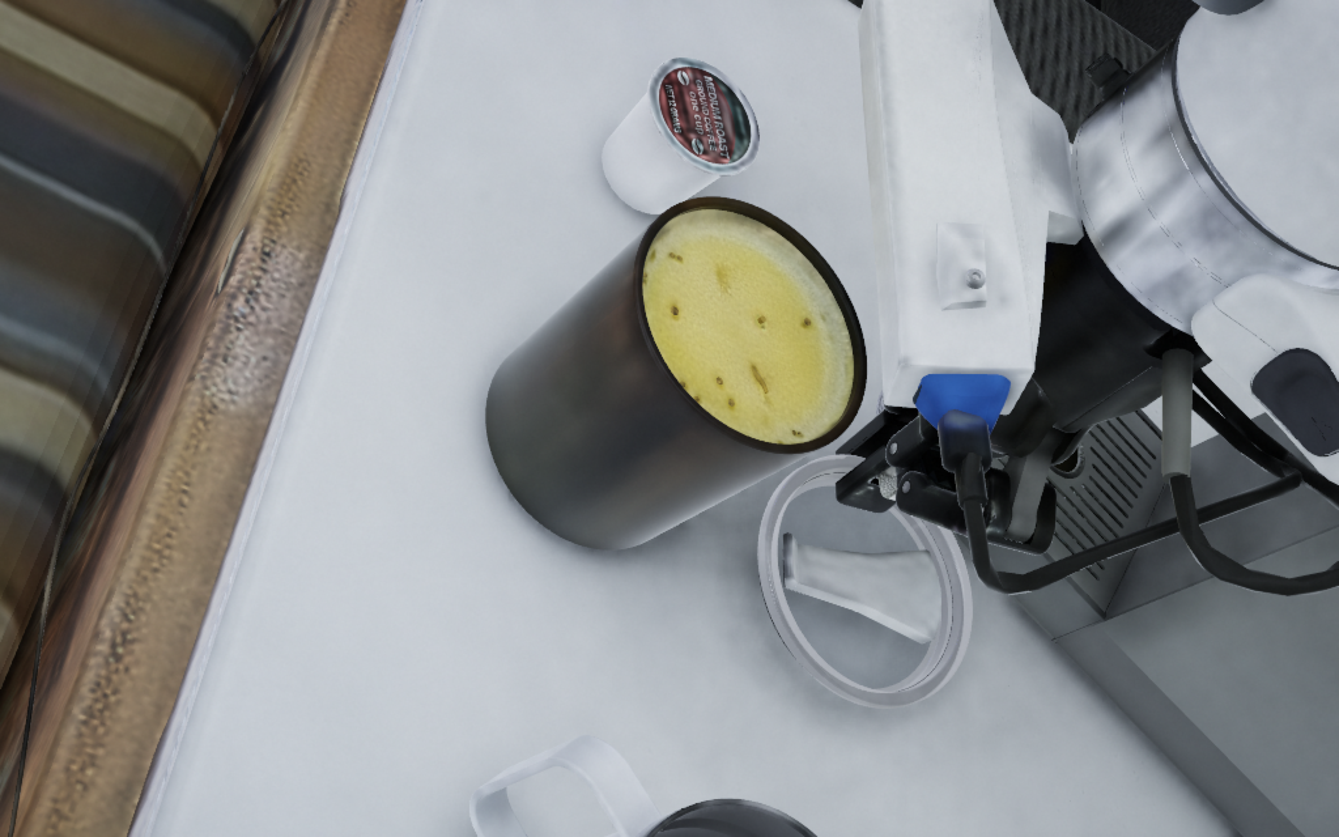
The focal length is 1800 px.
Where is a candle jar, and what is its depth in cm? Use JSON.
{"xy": [759, 328], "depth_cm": 56.9}
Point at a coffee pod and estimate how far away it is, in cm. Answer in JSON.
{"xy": [691, 120], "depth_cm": 66.2}
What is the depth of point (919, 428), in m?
0.60
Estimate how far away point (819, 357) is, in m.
0.58
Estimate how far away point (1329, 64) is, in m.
0.43
